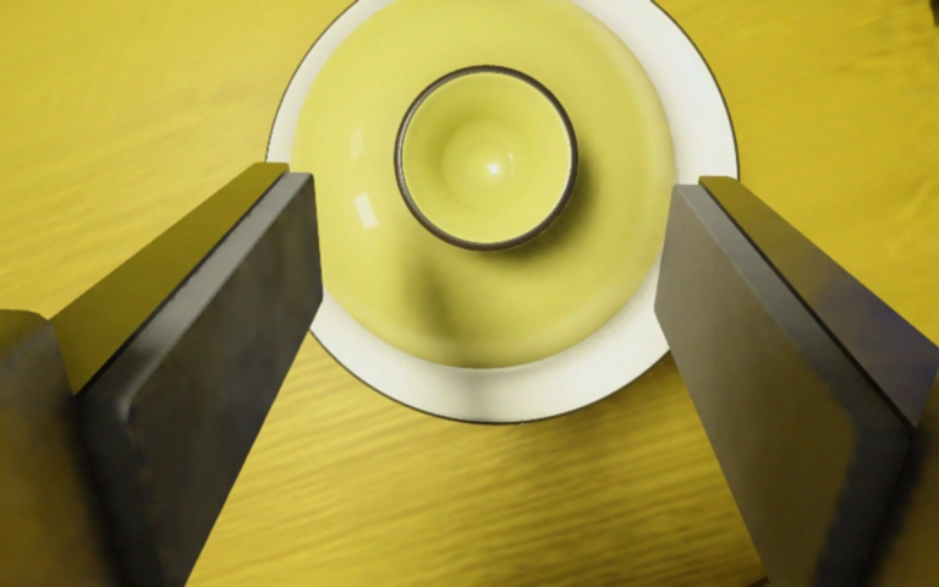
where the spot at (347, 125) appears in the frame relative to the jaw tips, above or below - above
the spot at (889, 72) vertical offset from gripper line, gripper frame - 3 mm up
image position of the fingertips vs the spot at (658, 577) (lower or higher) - higher
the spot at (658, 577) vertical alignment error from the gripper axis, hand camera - 118 mm down
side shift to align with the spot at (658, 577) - 46 mm right
